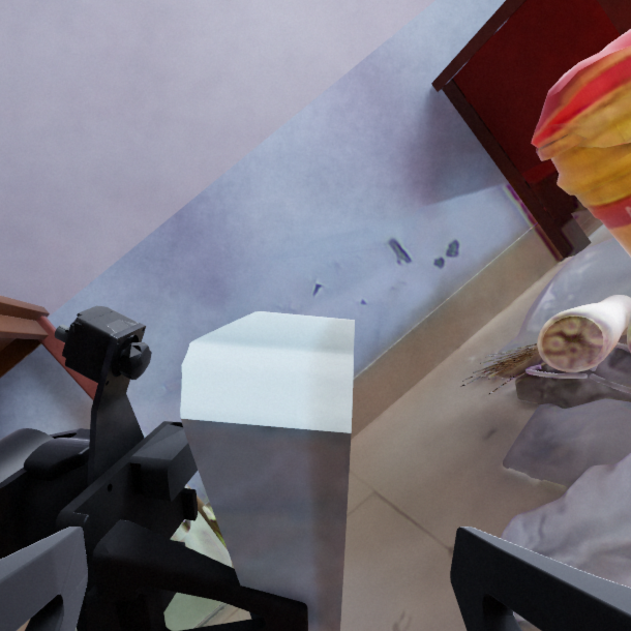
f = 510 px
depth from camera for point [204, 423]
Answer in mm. 138 mm.
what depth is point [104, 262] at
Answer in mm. 1320 mm.
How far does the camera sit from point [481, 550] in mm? 99 mm.
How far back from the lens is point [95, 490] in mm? 200 mm.
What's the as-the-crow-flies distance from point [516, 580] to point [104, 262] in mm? 1388 mm.
